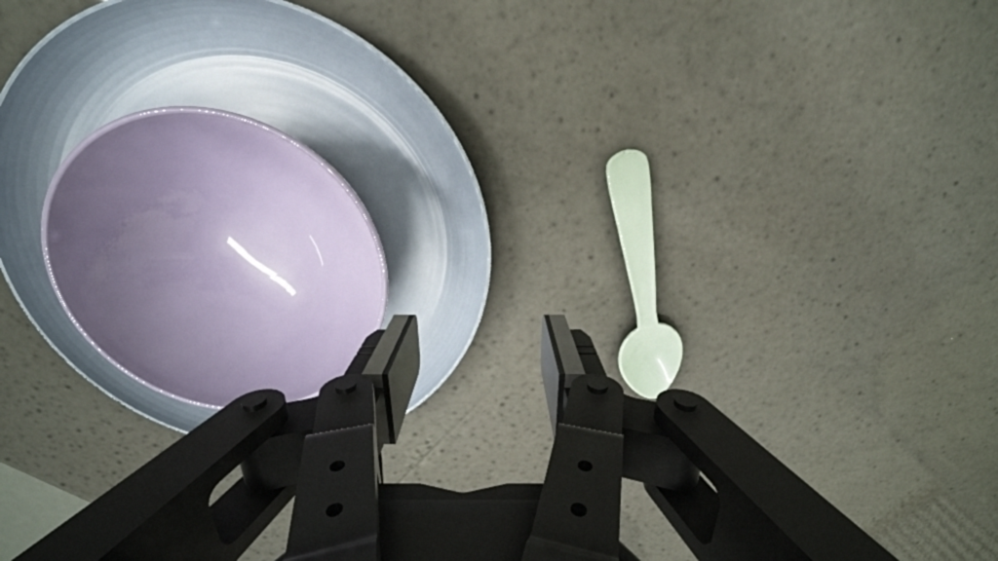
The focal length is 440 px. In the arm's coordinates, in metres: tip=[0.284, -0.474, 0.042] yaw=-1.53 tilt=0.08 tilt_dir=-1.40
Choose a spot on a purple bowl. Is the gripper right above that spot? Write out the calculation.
Purple bowl: pixel (183, 289)
Going straight down, the gripper lands at: (471, 251)
Error right in the image ≈ -0.146 m
Error up in the image ≈ -0.013 m
Image right, in the arm's axes = (cos(yaw), sin(yaw)) = (cos(-1.53), sin(-1.53)) = (0.041, -0.999)
Image up, in the arm's axes = (-sin(yaw), cos(yaw)) = (0.999, 0.041)
Move = error right * image right + error up * image up = -0.146 * (0.041, -0.999) + (-0.013) * (0.999, 0.041) = (-0.019, 0.145) m
Goal = tip + move = (0.284, -0.474) + (-0.019, 0.145) = (0.265, -0.329) m
Distance to move = sqrt((-0.019)^2 + 0.145^2) = 0.146 m
Lined up (within 0.02 m)? 0.146 >= 0.02, so no
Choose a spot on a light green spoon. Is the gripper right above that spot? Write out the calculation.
Light green spoon: pixel (660, 350)
Going straight down, the gripper lands at: (471, 251)
Error right in the image ≈ 0.120 m
Error up in the image ≈ -0.071 m
Image right, in the arm's axes = (cos(yaw), sin(yaw)) = (cos(-1.53), sin(-1.53)) = (0.041, -0.999)
Image up, in the arm's axes = (-sin(yaw), cos(yaw)) = (0.999, 0.041)
Move = error right * image right + error up * image up = 0.120 * (0.041, -0.999) + (-0.071) * (0.999, 0.041) = (-0.066, -0.123) m
Goal = tip + move = (0.284, -0.474) + (-0.066, -0.123) = (0.218, -0.597) m
Distance to move = sqrt((-0.066)^2 + (-0.123)^2) = 0.140 m
Lined up (within 0.02 m)? 0.140 >= 0.02, so no
